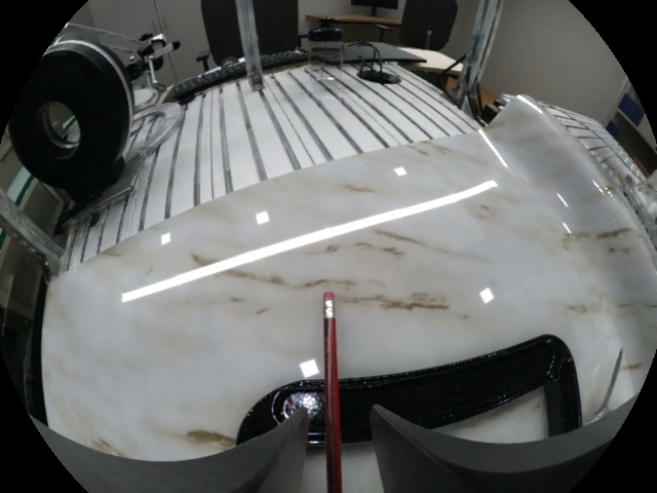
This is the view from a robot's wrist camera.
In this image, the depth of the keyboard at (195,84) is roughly 394 mm.
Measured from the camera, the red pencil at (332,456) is 84 mm away.
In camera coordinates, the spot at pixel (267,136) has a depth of 293 mm.
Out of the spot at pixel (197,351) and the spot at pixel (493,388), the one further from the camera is the spot at pixel (197,351).
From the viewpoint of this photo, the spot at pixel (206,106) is 367 mm away.
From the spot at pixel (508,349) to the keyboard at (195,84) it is 683 mm.
